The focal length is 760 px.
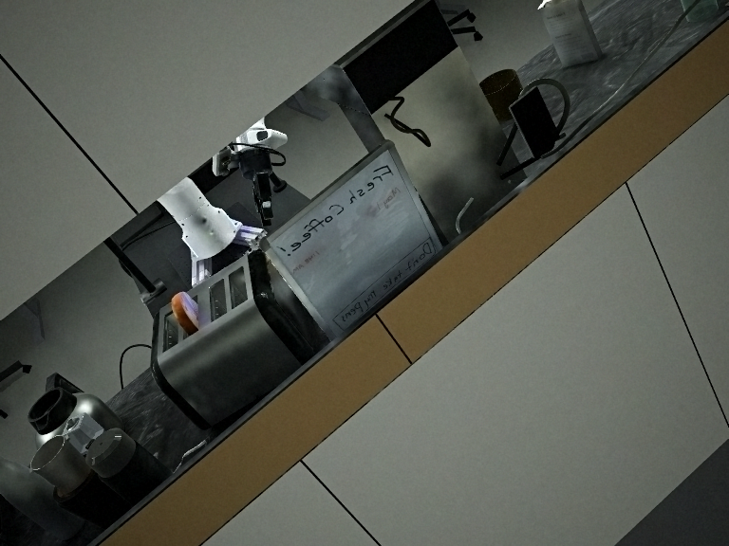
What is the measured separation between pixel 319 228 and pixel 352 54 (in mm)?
323

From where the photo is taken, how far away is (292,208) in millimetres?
2417

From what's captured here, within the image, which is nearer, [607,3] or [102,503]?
[102,503]

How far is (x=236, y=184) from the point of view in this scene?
2.79m

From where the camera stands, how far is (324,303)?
1373mm

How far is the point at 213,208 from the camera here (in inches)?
89.40

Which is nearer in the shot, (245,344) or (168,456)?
(245,344)

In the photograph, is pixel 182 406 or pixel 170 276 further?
pixel 170 276

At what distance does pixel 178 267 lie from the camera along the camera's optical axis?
2.48 metres

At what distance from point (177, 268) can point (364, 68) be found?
4.337 ft

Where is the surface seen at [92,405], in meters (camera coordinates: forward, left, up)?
(1.647, 0.586, -0.285)

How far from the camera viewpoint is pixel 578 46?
6.033 ft

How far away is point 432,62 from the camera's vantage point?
1.41 m

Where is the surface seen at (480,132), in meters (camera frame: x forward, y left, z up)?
(1.494, -0.227, 0.275)

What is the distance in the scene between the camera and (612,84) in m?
1.72

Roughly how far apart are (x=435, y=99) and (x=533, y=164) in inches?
12.87

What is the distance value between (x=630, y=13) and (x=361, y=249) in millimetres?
1079
